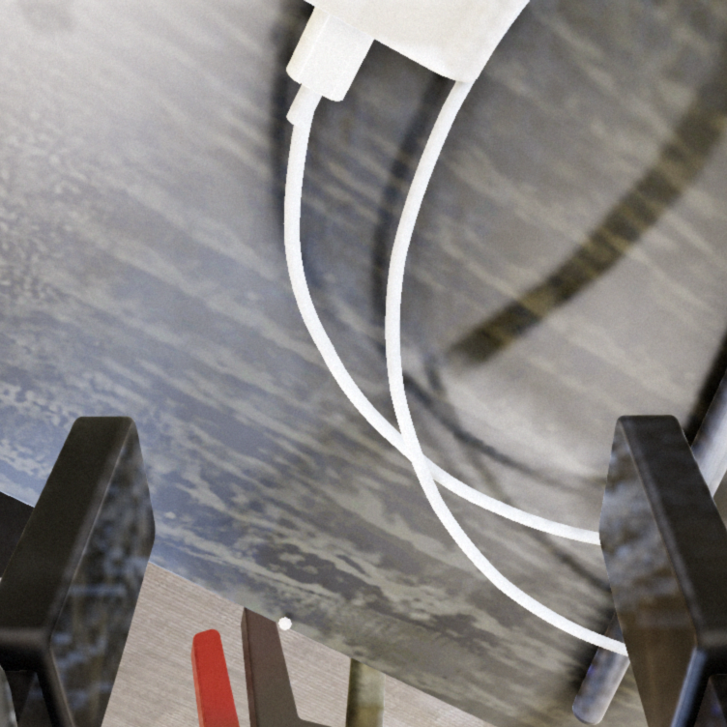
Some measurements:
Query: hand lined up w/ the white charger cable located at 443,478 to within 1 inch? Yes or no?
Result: no
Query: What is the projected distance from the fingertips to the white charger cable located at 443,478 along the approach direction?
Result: 2.0 inches
